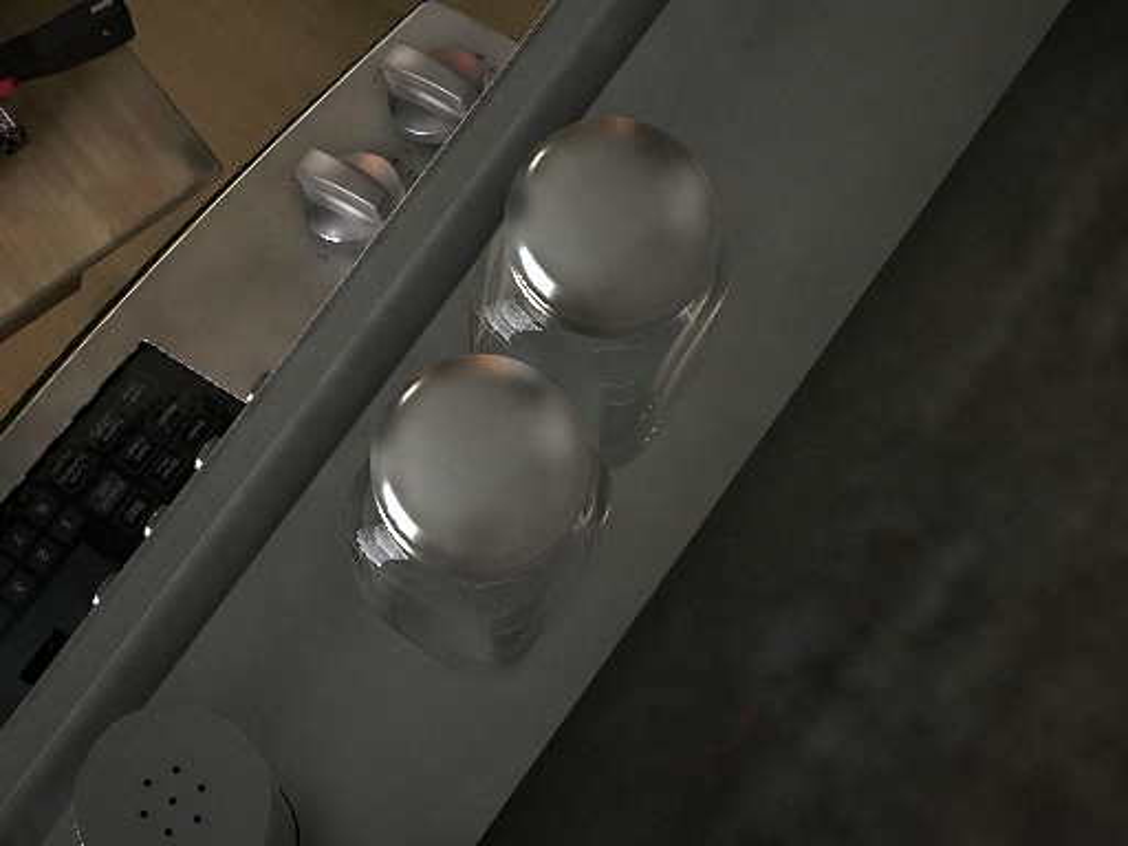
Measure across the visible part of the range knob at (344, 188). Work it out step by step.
Actual size ≈ 4.9 cm
Opposite edges: (312, 231), (370, 154)
Size in pixels = √((370 - 312)² + (231 - 154)²) = 96 px
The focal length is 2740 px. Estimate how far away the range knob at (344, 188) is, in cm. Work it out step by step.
Distance = focal length × actual size / size in pixels = 2740 × 4.9 / 96 = 139.9 cm
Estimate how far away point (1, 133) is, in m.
1.503
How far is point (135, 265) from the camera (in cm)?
231.1
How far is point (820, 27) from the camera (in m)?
0.562
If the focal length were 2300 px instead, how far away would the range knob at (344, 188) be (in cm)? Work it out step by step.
Distance = focal length × actual size / size in pixels = 2300 × 4.9 / 96 = 117.4 cm
